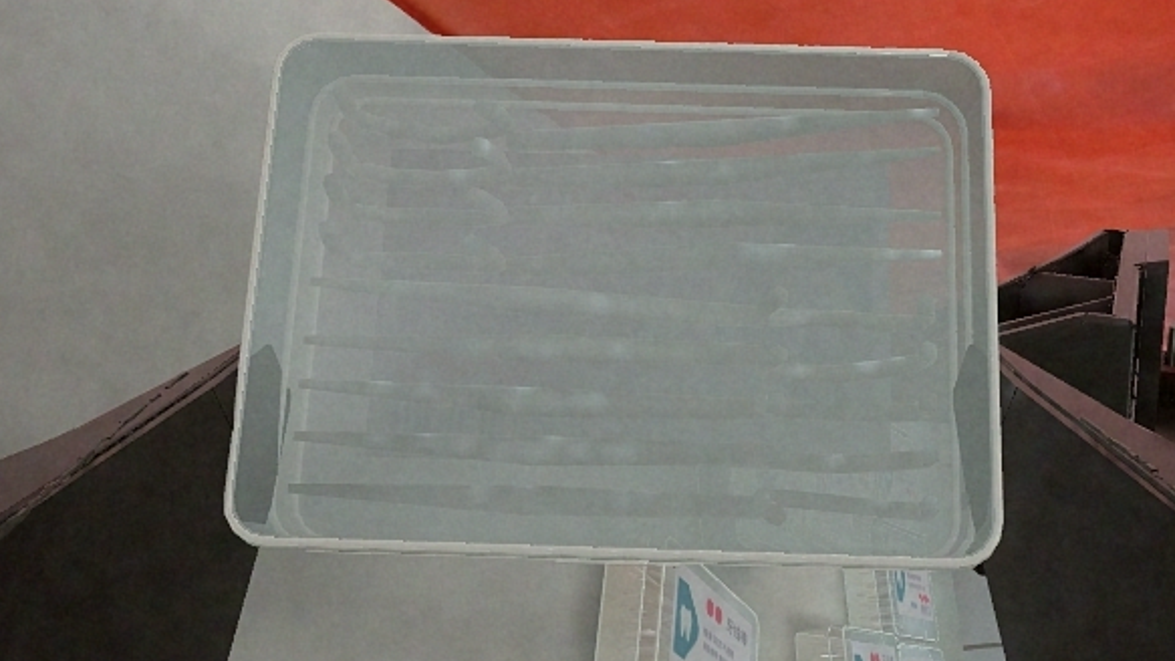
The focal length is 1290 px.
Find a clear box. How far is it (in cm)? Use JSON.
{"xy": [670, 212], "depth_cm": 13.8}
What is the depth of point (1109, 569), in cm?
10.6
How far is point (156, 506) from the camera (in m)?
0.115
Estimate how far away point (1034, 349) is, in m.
0.222
